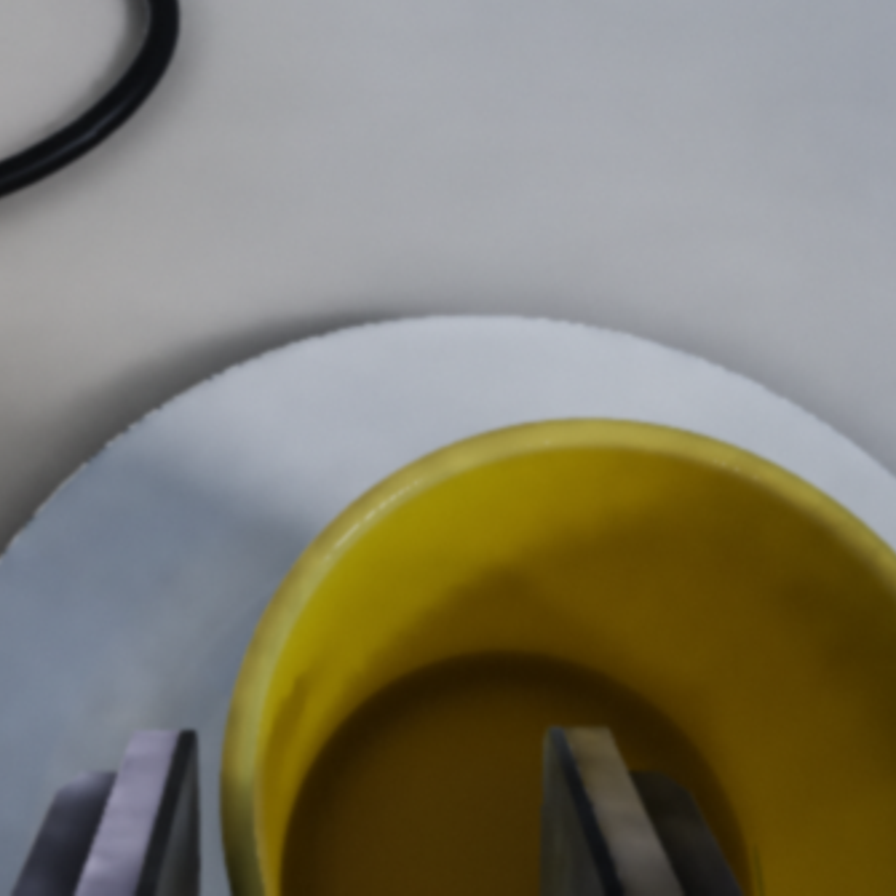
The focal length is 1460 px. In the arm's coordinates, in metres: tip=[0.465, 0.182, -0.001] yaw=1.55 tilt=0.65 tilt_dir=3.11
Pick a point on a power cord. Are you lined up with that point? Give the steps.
Power cord: at (100, 129)
Going straight down, the gripper lands at: (352, 893)
Gap right in the picture ≈ -0.050 m
Gap up in the picture ≈ 0.146 m
Picture right, in the arm's axes = (cos(yaw), sin(yaw)) = (cos(1.55), sin(1.55)) = (0.021, 1.000)
Picture up, in the arm's axes = (-sin(yaw), cos(yaw)) = (-1.000, 0.021)
Move = gap right × picture right + gap up × picture up = -0.050 × (0.021, 1.000) + 0.146 × (-1.000, 0.021) = (-0.147, -0.047) m
New position = tip + move = (0.465, 0.182) + (-0.147, -0.047) = (0.318, 0.135) m
Distance to move = √((-0.147)² + (-0.047)²) = 0.154 m
Lined up (within 0.02 m)? 0.154 ≥ 0.02, so no
